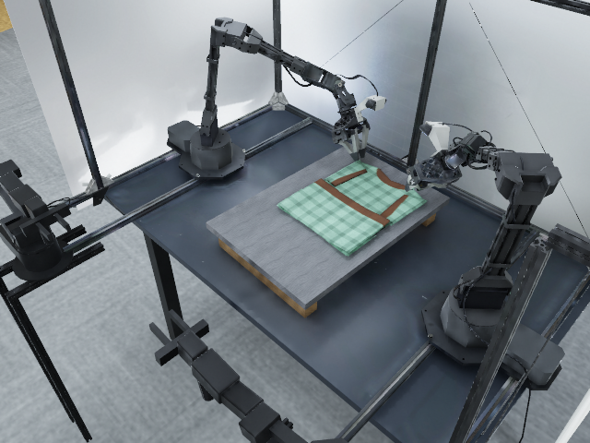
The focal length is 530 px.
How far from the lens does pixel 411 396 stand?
3.587 ft

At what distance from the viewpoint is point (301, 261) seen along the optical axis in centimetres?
126.7

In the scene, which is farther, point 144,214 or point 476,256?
point 144,214

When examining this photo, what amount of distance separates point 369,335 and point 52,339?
57.20 inches

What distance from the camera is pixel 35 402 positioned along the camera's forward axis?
74.25 inches

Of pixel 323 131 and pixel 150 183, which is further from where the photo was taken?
pixel 323 131

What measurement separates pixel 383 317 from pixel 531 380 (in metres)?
0.34

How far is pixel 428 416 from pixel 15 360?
1653 millimetres

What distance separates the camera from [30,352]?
2047 millimetres

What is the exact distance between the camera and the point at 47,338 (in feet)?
6.88

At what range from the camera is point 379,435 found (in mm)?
1798

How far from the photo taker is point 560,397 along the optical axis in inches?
74.99

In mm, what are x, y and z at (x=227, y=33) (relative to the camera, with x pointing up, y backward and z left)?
(484, -1360, 175)

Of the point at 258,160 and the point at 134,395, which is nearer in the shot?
the point at 258,160

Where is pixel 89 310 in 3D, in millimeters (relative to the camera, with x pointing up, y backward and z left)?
(-371, -2200, 857)

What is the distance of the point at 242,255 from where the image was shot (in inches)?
50.96

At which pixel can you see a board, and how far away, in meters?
(264, 247), 1.303 meters

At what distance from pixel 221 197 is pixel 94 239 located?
1.239 feet
